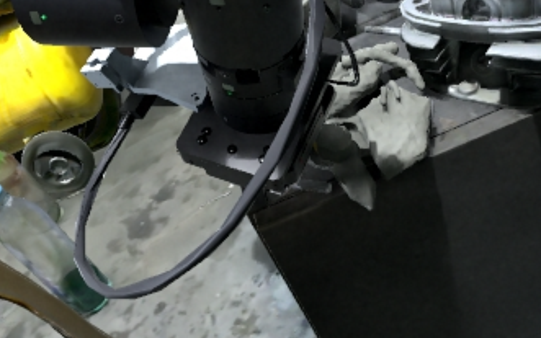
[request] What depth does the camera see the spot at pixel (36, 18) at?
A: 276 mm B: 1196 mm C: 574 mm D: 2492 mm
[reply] A
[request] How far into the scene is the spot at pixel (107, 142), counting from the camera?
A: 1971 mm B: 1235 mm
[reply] B
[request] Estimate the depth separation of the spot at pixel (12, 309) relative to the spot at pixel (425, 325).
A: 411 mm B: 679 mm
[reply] A
